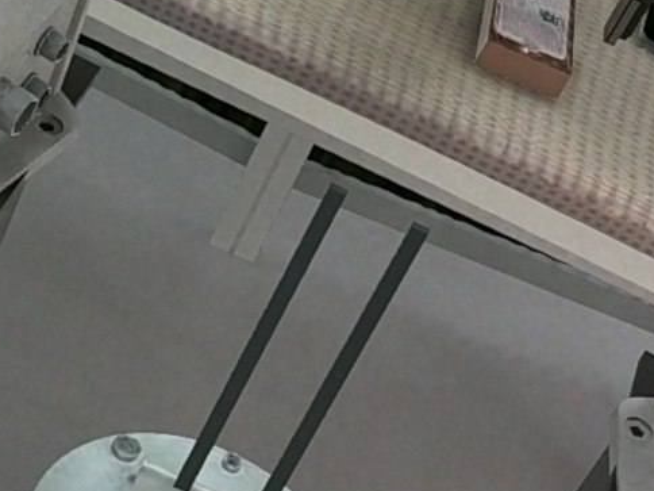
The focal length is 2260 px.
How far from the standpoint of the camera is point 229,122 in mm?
2263

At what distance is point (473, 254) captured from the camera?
2.30m

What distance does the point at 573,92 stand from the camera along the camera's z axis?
4.593ft

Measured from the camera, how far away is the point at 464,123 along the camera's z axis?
1.33 metres

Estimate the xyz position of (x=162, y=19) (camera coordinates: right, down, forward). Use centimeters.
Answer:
(-9.5, -13.1, 132.5)

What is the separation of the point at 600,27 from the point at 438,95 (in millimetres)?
183

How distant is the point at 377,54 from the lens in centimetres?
134.3

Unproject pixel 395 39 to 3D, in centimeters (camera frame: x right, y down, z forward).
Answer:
(4.1, -12.3, 136.3)

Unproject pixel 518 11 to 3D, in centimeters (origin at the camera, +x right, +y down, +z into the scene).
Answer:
(11.8, -14.4, 140.0)

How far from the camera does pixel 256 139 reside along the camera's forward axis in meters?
2.26

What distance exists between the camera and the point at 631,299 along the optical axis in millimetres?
2316

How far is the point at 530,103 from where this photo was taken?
137.1 centimetres

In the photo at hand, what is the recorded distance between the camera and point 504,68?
1372mm
